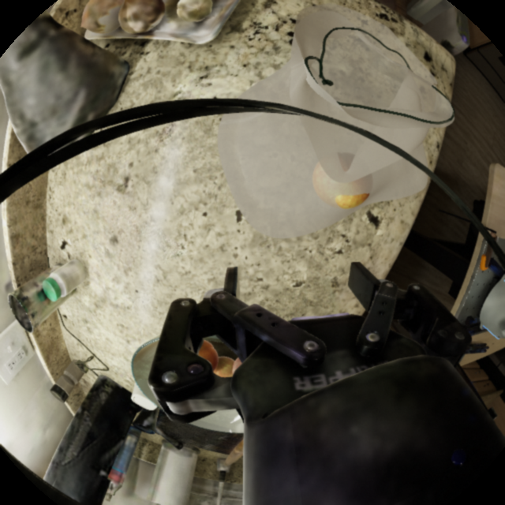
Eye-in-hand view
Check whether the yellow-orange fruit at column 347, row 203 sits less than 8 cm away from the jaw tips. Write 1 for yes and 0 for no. 0
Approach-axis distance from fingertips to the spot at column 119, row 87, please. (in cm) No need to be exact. 13 cm.
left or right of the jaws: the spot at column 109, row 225 Left.
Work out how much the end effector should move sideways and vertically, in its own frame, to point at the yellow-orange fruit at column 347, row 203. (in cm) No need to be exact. Right: 7 cm and up: 5 cm.
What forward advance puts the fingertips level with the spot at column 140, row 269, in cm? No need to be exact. 14 cm.
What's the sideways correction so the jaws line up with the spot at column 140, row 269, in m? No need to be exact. Left: 0.21 m.
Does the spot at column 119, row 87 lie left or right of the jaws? Left.
